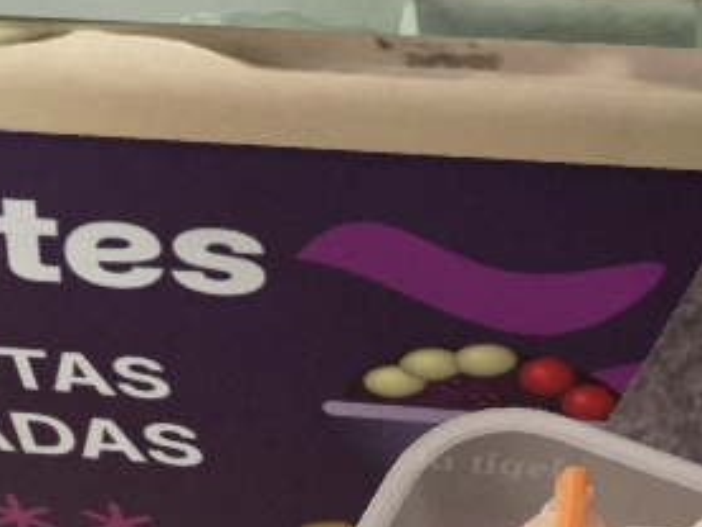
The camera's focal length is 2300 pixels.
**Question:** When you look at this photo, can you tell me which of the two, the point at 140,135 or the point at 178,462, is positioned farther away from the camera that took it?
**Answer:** The point at 178,462, by depth.

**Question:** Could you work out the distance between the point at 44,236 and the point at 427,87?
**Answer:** It's about 0.35 m.

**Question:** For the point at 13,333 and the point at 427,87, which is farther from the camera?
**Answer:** The point at 13,333 is further away.

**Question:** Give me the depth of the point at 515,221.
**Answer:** Roughly 1.56 m.

